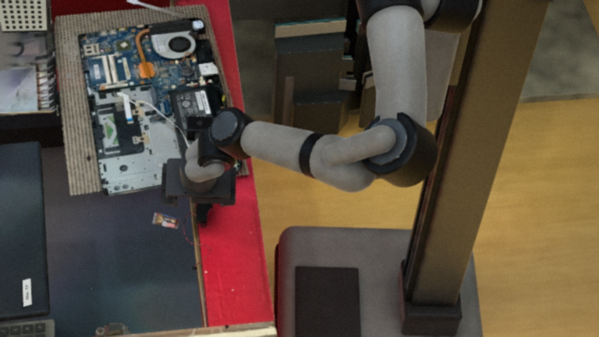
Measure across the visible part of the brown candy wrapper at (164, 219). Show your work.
Real size ≈ 4.5 cm
Edges: (153, 217), (179, 223)
Size in pixels = √((179 - 153)² + (223 - 217)²) = 27 px
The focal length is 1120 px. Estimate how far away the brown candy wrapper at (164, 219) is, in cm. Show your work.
Distance = focal length × real size / size in pixels = 1120 × 4.5 / 27 = 186.7 cm
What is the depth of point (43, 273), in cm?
176.2
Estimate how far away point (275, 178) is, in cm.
304.4
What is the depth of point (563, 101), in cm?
327.8
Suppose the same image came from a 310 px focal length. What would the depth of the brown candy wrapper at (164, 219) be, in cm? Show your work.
Distance = focal length × real size / size in pixels = 310 × 4.5 / 27 = 51.7 cm
